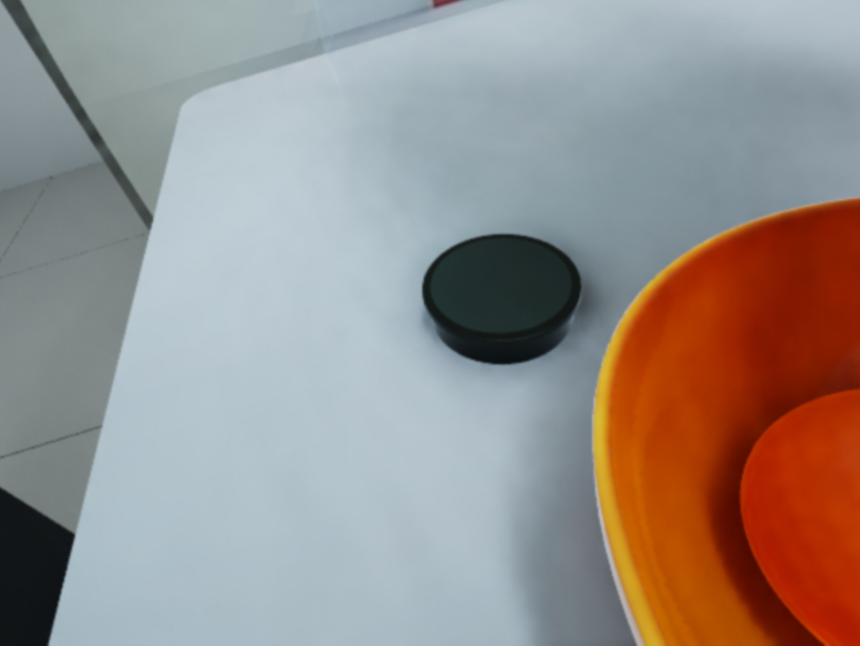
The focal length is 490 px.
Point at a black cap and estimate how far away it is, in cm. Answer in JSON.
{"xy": [491, 273], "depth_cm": 15.0}
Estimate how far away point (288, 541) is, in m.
0.116
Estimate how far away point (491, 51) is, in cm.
31.9
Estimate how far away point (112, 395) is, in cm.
16.3
